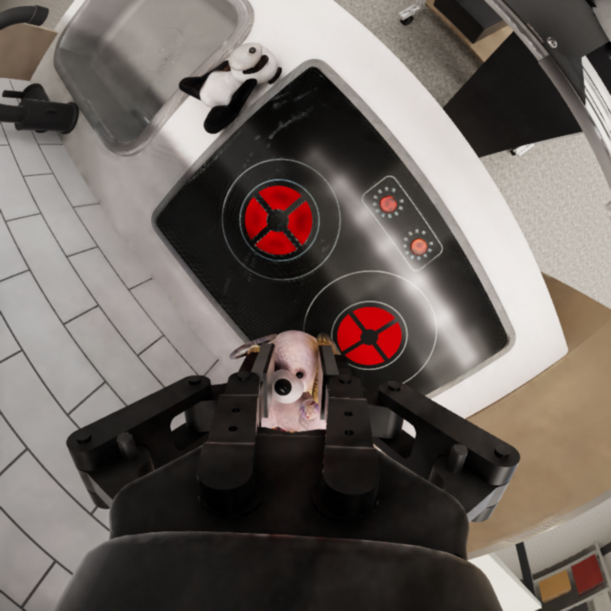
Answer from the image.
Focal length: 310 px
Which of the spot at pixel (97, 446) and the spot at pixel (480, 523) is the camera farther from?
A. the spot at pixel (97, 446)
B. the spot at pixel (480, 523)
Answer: B. the spot at pixel (480, 523)
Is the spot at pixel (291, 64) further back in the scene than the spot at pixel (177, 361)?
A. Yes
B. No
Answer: B. No
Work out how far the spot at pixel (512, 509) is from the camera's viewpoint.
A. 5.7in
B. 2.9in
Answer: A. 5.7in
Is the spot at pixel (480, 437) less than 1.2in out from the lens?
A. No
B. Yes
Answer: A. No
